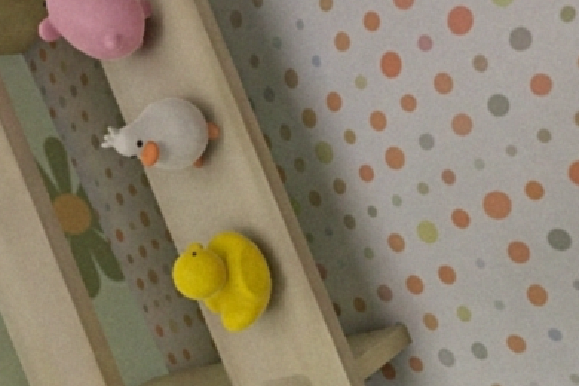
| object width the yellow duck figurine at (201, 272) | 38 millimetres. |
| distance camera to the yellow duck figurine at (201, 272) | 234 millimetres. |
